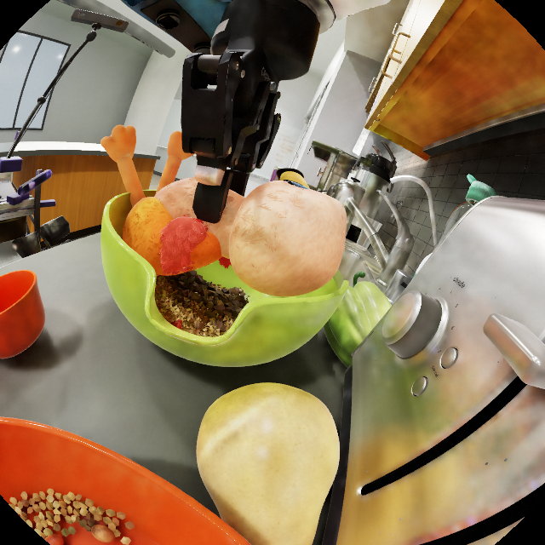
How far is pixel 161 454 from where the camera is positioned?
0.094 metres

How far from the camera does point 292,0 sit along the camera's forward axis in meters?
0.085

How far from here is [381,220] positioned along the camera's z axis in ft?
3.932

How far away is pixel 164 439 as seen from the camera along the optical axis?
0.336ft

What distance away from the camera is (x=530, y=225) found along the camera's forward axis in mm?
61

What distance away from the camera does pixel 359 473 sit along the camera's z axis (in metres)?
0.076

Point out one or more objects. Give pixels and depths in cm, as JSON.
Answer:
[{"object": "faucet", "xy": [342, 190], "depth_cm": 58.5}, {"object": "pale yellow toy food", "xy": [281, 472], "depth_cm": 6.5}, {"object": "plush bird", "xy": [269, 243], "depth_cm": 13.0}, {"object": "cabinet door", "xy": [408, 63], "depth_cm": 28.8}]

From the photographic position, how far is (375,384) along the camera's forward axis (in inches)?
4.64

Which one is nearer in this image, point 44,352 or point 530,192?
point 44,352

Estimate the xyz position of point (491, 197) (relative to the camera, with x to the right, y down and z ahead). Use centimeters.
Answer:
(14.9, -5.1, 11.1)

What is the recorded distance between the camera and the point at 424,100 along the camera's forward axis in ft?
1.445

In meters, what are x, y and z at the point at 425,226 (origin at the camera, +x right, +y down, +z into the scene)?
(0.498, -0.148, 0.671)

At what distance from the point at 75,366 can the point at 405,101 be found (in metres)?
0.858

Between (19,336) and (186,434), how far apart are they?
11.4 centimetres

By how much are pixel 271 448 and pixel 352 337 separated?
14.5cm

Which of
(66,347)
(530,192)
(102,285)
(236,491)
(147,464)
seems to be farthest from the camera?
(530,192)

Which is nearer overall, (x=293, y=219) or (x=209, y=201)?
(x=293, y=219)

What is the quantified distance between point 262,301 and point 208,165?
3.65 inches
